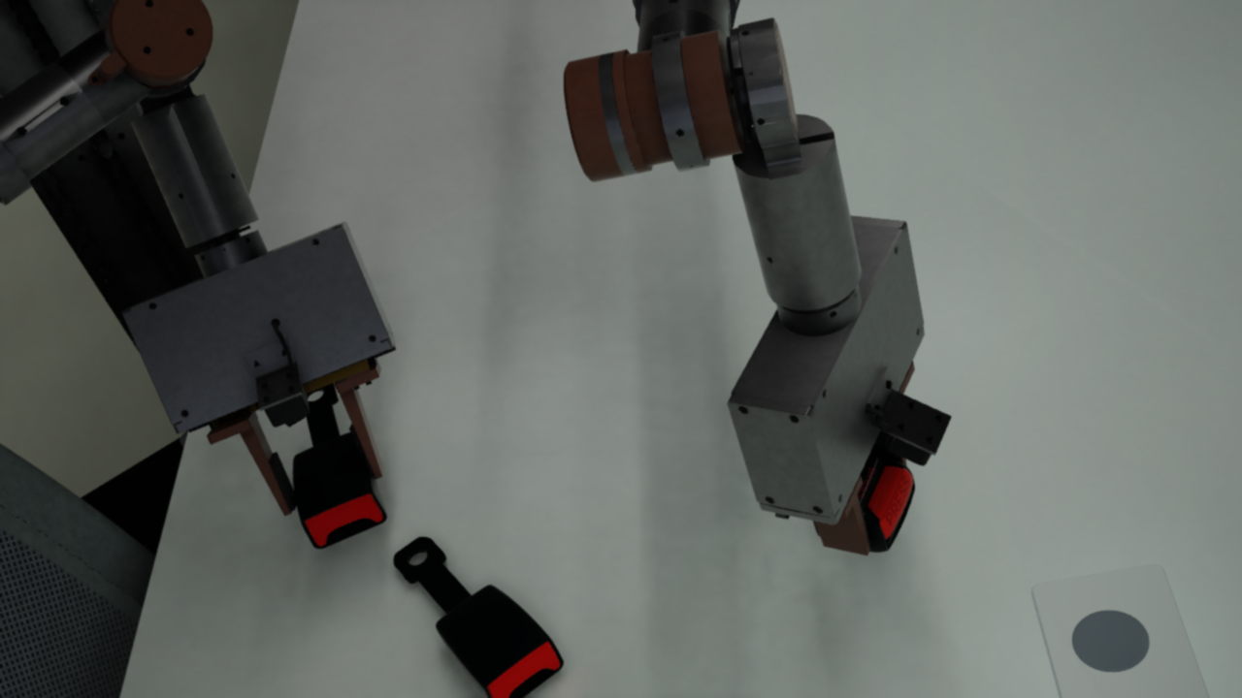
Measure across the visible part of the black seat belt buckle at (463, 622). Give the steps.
True span ≈ 4.7 cm
Edges: (441, 639), (503, 592)
Apparent span = sqrt((503 - 441)^2 + (639 - 592)^2) = 78 px
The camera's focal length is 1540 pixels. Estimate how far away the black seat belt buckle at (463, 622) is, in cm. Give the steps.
Depth = focal length * true span / apparent span = 1540 * 4.7 / 78 = 92.8 cm
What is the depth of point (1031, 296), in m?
1.05
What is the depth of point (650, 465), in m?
1.03
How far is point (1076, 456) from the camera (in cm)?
94.5
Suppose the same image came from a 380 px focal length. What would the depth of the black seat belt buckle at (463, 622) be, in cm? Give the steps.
Depth = focal length * true span / apparent span = 380 * 4.7 / 78 = 22.9 cm
